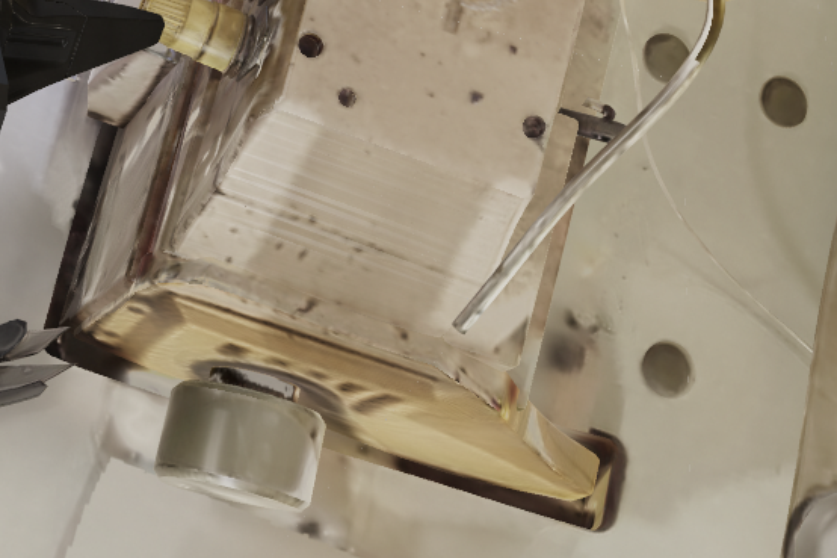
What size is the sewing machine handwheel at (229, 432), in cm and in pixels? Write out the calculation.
Real size ≈ 6.3 cm
Endpoints: (165, 418), (320, 453)
Size in pixels = √((320 − 165)² + (453 − 418)²) = 159 px
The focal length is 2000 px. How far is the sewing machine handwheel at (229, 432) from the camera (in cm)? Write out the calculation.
Depth = focal length × real size / size in pixels = 2000 × 6.3 / 159 = 79.2 cm
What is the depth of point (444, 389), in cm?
77.4
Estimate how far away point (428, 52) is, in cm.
70.7
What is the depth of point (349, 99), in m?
0.696
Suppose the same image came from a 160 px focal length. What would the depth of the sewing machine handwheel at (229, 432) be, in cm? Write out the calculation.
Depth = focal length × real size / size in pixels = 160 × 6.3 / 159 = 6.3 cm
